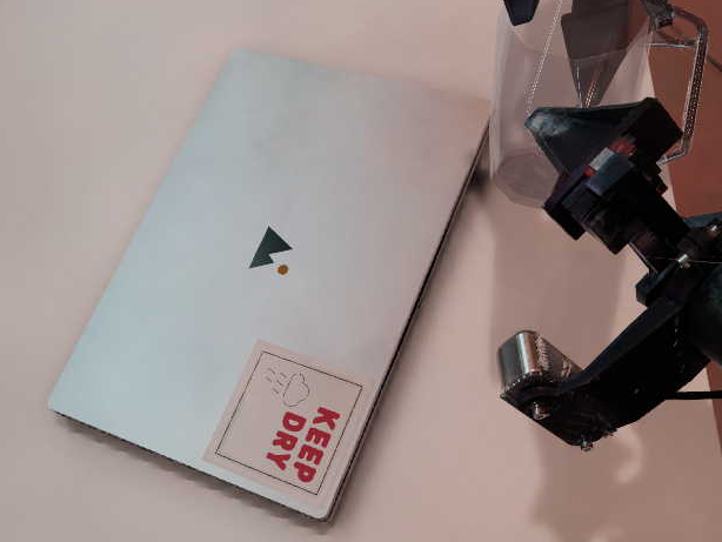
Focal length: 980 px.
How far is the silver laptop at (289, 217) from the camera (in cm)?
73.3
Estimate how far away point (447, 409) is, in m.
0.65
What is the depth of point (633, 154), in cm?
37.5
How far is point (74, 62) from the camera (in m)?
0.88
